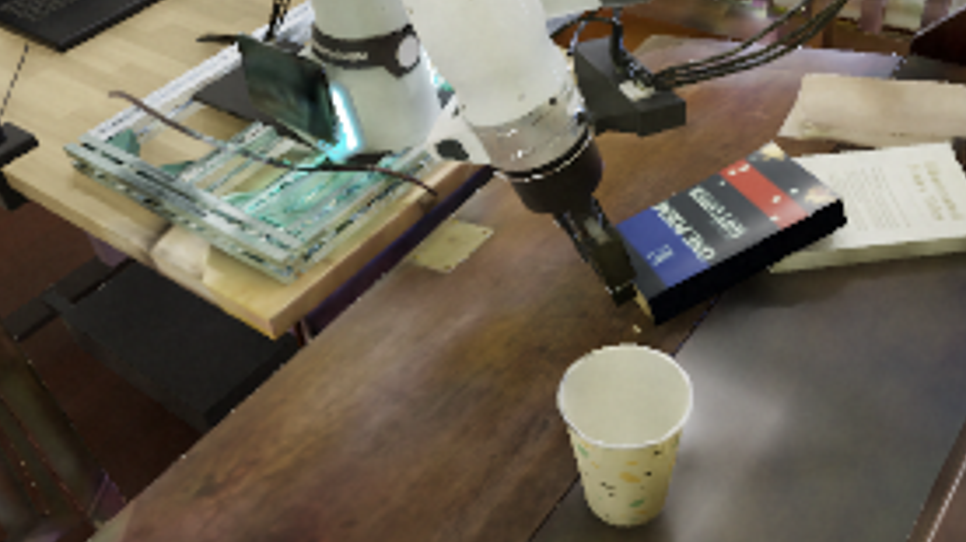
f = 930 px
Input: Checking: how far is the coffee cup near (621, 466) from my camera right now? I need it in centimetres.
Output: 60.2
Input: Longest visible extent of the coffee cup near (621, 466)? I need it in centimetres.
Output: 12.7
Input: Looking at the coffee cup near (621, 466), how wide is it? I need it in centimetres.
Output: 7.1
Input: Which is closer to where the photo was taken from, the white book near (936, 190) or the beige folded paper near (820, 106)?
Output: white book
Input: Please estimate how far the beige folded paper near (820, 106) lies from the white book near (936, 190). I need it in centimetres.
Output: 18.5
